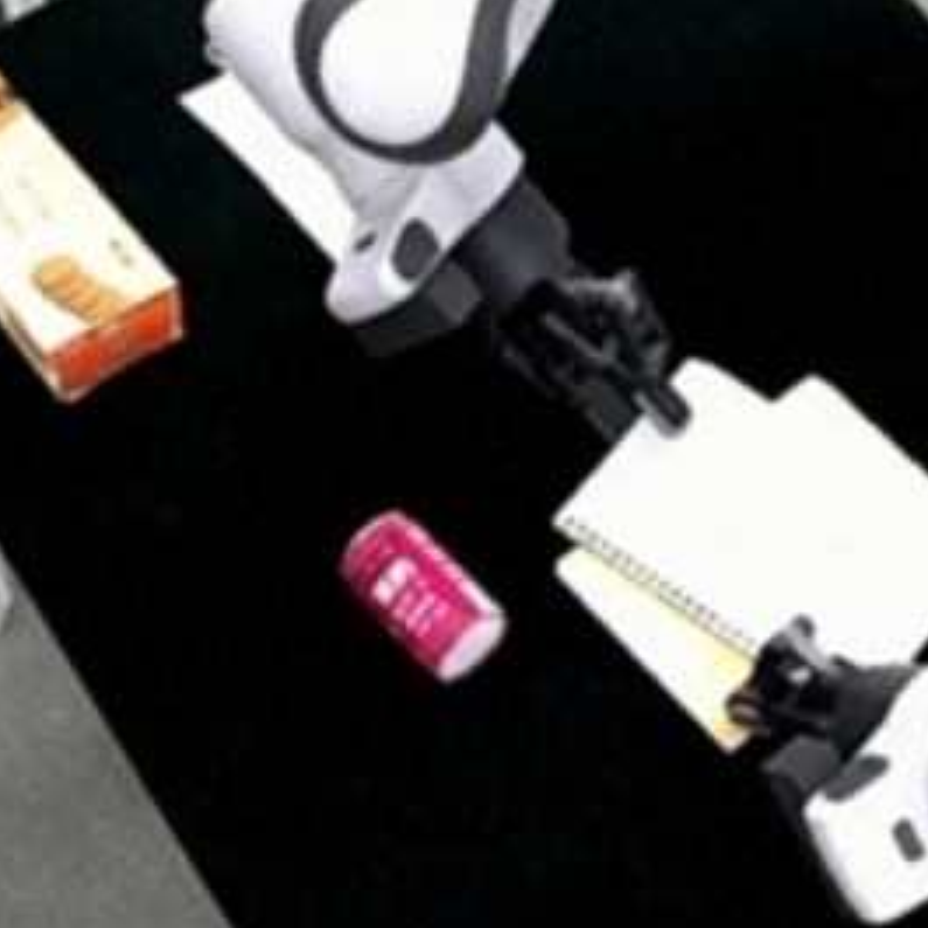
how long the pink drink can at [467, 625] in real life 0.098 m
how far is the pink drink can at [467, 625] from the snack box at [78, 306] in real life 0.311 m
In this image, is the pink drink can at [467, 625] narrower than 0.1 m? yes
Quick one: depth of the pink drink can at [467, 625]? 0.981 m
